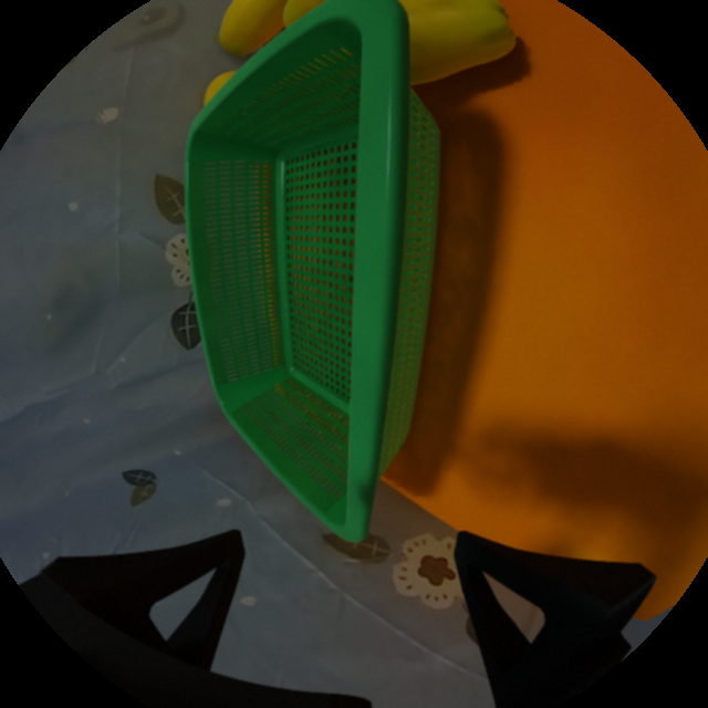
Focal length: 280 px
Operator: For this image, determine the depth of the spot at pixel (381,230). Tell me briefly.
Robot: The camera is 0.082 m from the spot at pixel (381,230).
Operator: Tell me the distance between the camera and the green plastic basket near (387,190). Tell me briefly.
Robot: About 0.075 m.
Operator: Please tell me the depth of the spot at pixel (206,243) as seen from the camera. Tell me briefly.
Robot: Its depth is about 0.247 m.
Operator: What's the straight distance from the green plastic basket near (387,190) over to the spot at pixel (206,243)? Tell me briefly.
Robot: They're about 0.245 m apart.
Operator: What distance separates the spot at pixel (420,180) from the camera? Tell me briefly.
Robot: It's about 0.127 m away.
